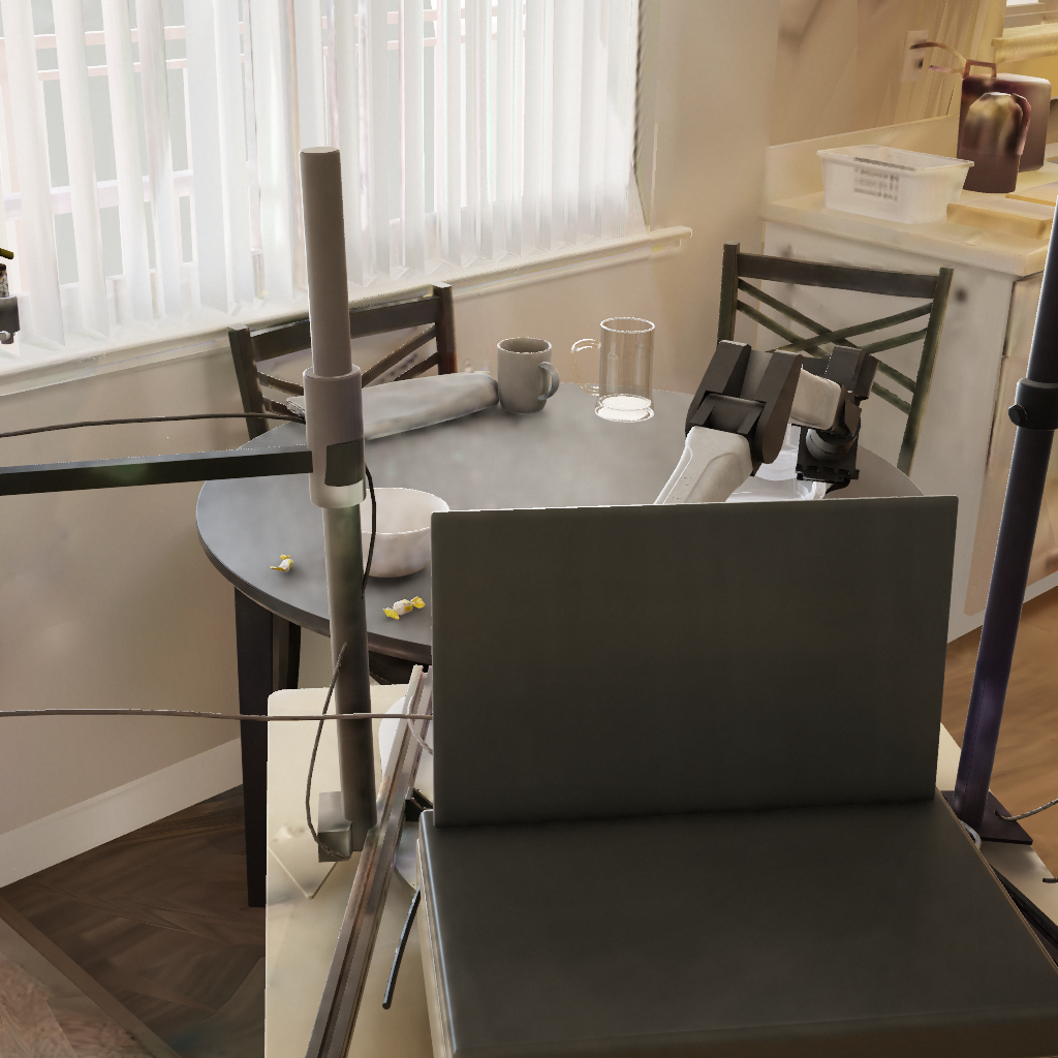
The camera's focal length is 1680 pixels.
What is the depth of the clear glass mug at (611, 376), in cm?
280.0
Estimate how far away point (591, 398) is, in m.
2.870
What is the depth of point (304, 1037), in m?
1.268
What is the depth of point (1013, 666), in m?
3.609
